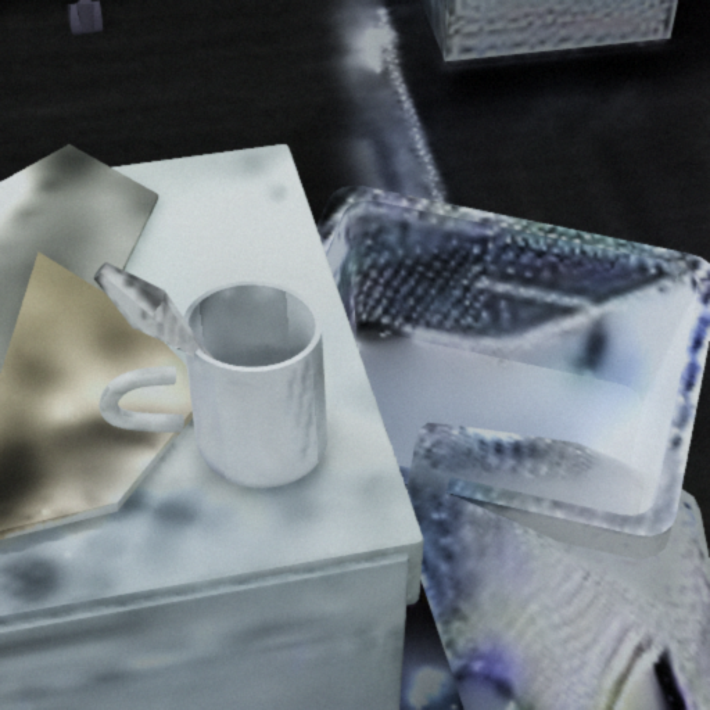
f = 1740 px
**Question:** ok so point (511, 562) and the white mug at (250, 386), which one is further away from the camera in this shot
**Answer:** point (511, 562)

**Question:** ok so the grey plastic utensil at (132, 293) and point (487, 544), which one is further away from the camera in this shot
**Answer:** point (487, 544)

**Question:** ok so point (634, 479) and point (97, 308), which one is further away from the camera in this shot
**Answer:** point (634, 479)

